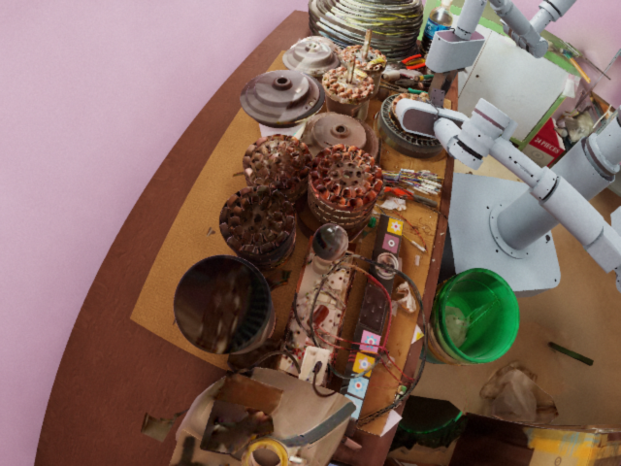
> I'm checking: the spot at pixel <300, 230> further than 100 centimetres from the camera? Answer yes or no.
No
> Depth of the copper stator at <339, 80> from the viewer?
The distance from the camera to the copper stator at <339, 80> is 63.1 centimetres.
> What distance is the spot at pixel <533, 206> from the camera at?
The camera sees the spot at pixel <533, 206> at a depth of 82.5 centimetres.
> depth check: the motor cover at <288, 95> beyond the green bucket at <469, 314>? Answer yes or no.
No
